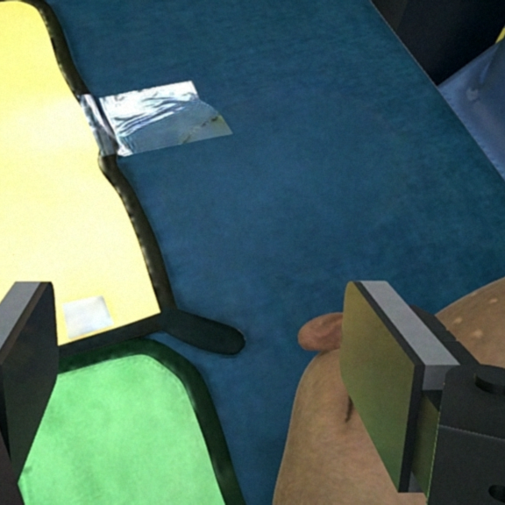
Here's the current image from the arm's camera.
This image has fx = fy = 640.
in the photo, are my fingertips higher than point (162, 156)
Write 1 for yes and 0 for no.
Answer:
0
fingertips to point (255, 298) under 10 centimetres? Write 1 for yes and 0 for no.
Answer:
0
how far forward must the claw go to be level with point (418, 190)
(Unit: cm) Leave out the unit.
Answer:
26.2
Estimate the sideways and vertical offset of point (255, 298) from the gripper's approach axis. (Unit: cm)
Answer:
3.7 to the right and 7.9 down
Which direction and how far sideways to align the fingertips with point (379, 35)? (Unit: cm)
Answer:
13.8 to the right
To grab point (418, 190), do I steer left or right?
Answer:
right
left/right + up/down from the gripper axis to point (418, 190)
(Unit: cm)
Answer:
14.1 to the right and 3.2 down
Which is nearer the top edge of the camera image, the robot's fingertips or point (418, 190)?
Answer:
point (418, 190)
